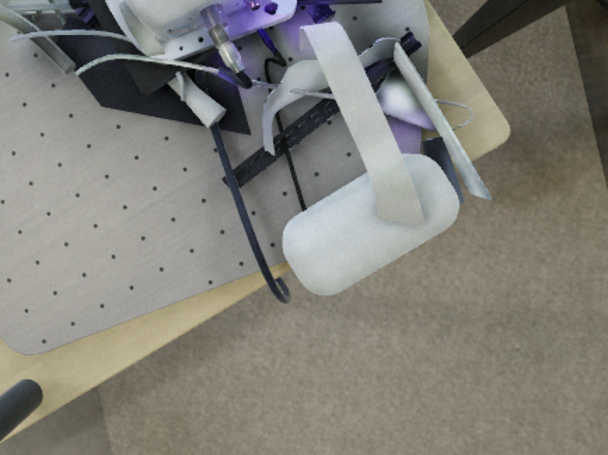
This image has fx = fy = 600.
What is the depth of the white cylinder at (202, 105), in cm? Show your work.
Real size ≈ 5.0 cm
Edges: (185, 87), (218, 121)
Size in the image = √((218 - 185)² + (121 - 87)²) = 47 px
Distance from the camera = focal length × real size / size in the image = 600 × 5.0 / 47 = 63.8 cm
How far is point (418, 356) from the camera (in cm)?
135.1
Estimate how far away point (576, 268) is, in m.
1.313
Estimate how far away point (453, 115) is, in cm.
64.1
